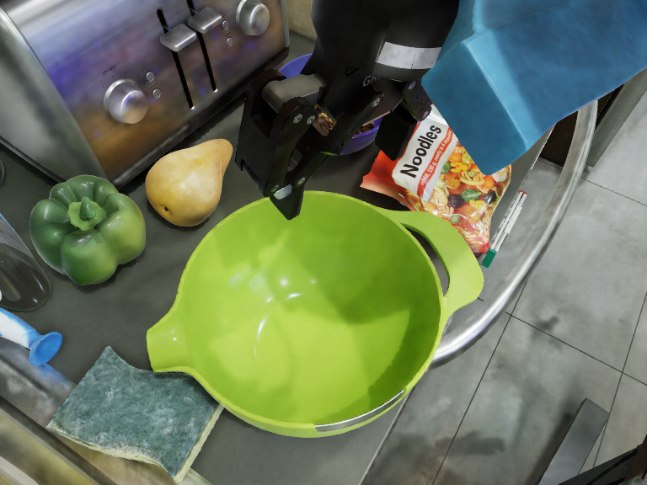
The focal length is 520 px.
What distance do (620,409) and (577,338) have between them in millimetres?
194

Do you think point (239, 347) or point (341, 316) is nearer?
point (239, 347)

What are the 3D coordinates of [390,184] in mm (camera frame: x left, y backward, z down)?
(-65, -505, -56)

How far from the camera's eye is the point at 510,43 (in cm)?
15.9

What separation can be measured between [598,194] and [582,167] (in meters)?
1.133

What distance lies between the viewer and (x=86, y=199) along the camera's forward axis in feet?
1.278

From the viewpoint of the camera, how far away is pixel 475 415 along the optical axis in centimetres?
126.8

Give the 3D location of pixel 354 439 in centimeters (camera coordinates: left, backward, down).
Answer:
(-2.4, -40.3, 15.2)

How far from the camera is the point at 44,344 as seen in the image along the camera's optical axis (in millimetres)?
424

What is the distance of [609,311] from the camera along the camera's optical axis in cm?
143.7

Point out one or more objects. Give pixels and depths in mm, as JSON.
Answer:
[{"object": "light green bowl", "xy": [320, 309], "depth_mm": 460}, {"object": "green bell pepper", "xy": [98, 239], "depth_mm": 411}, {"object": "yellow-orange produce", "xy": [178, 180], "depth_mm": 464}]

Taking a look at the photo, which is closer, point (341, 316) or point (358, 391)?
point (358, 391)

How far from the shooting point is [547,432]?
1250 millimetres

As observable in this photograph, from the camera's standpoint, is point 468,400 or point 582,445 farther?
point 468,400

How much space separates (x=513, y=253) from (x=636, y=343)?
388 mm

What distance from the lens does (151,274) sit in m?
0.481

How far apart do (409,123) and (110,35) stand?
26.2 centimetres

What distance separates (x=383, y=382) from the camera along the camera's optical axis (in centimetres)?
40.2
